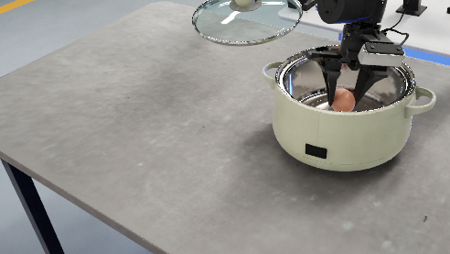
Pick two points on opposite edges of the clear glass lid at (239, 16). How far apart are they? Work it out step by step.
Physical span: about 23.3 cm
Endpoints: (192, 16), (301, 16)
Apparent span = 301 - 192 = 109 px
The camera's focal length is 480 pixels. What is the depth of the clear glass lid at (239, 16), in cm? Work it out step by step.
Depth = focal length * physical span / apparent span = 480 * 23.3 / 109 = 102.6 cm
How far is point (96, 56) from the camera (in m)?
1.27
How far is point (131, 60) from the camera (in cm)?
123.6
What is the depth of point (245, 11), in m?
0.97
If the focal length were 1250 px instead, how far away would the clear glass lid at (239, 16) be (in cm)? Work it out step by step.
Depth = focal length * physical span / apparent span = 1250 * 23.3 / 109 = 267.2 cm
